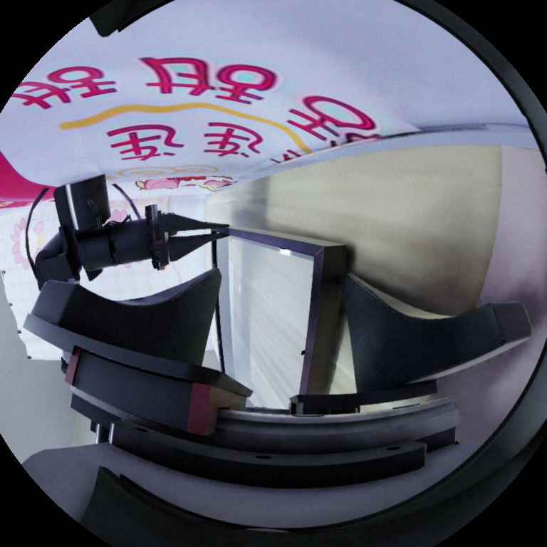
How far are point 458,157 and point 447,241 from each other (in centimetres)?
4.2

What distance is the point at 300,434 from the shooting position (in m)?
0.027

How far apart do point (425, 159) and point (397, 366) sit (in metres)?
0.101

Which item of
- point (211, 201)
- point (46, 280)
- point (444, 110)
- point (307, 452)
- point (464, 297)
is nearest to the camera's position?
point (307, 452)

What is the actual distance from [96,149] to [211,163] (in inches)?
5.29

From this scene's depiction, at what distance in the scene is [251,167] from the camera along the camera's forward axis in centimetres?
25.2

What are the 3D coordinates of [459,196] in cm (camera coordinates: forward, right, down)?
(7.1, 8.7, -3.6)

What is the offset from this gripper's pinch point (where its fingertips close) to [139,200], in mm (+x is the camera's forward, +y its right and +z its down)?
(490, -471, -251)

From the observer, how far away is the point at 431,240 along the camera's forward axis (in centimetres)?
9.0

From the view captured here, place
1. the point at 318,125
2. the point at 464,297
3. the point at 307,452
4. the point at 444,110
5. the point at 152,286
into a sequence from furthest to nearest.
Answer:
the point at 152,286 → the point at 318,125 → the point at 464,297 → the point at 444,110 → the point at 307,452

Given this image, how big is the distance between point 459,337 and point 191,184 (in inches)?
20.54

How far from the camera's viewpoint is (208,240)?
0.254 metres

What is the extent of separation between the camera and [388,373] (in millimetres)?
77

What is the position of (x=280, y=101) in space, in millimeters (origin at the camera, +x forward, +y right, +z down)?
(95, 4, -96)

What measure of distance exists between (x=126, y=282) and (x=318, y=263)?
81.3 cm

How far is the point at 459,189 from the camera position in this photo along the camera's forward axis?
0.231 ft

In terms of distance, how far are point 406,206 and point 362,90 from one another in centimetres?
6.6

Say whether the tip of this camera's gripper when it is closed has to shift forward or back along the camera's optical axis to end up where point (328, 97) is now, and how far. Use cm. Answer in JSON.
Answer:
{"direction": "back", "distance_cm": 6.5}

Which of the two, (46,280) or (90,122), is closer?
(90,122)

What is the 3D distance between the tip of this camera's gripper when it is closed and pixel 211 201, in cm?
55.0

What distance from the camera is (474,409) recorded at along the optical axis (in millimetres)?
59

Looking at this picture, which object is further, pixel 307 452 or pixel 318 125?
pixel 318 125

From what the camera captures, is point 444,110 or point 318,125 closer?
point 444,110

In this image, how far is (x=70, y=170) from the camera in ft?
0.447

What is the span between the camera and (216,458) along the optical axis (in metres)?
0.020

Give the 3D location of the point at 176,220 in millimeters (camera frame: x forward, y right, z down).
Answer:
(231, -113, -61)

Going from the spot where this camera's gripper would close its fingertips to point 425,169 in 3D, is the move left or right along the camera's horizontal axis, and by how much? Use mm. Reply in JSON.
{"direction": "right", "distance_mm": 73}
